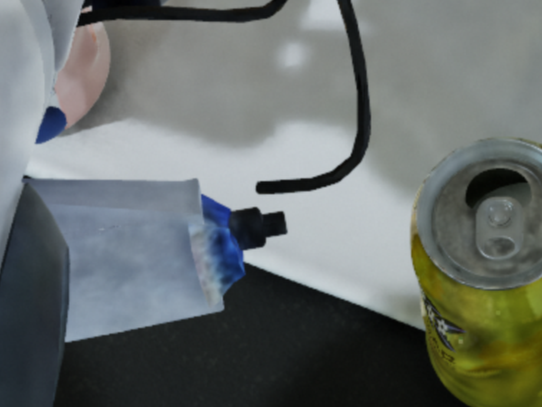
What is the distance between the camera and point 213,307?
3.328 feet

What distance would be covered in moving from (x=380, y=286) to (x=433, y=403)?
47mm

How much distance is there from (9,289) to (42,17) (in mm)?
98

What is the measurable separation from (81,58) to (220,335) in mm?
114

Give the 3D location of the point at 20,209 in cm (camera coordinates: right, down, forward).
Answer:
(-6.6, 0.2, 88.2)

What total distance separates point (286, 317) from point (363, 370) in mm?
35

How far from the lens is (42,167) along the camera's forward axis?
4.084 feet

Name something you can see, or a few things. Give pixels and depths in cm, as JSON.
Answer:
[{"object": "yellow can", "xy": [529, 249], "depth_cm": 110.2}]

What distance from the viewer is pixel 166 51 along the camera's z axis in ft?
4.169

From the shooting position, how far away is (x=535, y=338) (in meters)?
1.117

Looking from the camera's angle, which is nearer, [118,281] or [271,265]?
[118,281]

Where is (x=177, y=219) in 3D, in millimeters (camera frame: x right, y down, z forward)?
(-28, 5, 996)

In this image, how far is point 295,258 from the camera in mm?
1226

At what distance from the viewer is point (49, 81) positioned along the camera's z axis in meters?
0.939

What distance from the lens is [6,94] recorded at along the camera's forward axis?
83.7cm

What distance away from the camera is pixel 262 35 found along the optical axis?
1268 mm
